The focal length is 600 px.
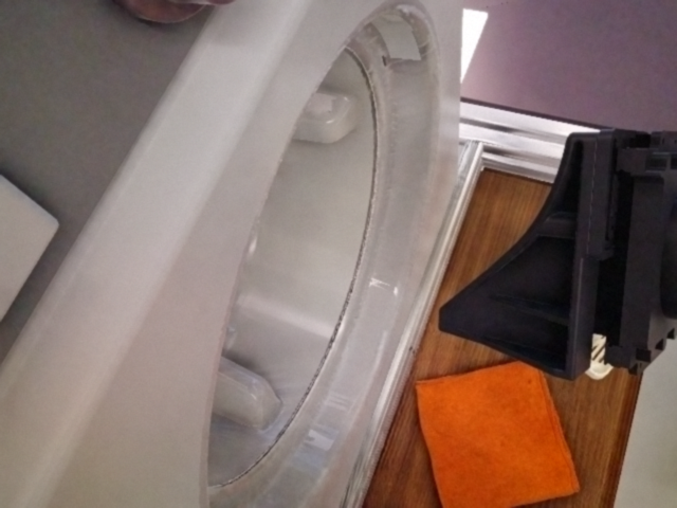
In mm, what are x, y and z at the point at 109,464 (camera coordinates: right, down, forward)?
(-53, 48, 138)

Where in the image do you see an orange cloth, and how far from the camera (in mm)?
(519,460), 447 mm

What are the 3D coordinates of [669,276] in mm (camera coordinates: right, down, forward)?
(129, 9, 233)

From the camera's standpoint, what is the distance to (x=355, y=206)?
0.418 meters

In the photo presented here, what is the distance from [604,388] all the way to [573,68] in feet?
1.493

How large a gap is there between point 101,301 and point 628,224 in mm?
219

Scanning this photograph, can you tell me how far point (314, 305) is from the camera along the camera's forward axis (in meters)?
0.429

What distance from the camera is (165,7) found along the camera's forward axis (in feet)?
0.410

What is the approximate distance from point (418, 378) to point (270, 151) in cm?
36.1

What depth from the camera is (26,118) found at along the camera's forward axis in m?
0.108

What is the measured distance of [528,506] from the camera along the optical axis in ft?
1.449

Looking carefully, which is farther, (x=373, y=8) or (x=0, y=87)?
(x=373, y=8)

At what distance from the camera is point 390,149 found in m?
0.395

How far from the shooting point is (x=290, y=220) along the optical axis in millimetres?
439

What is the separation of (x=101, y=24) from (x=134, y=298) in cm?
5.7

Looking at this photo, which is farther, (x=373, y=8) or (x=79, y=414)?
(x=373, y=8)

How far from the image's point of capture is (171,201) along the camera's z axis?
0.463ft

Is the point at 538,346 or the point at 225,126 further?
the point at 538,346
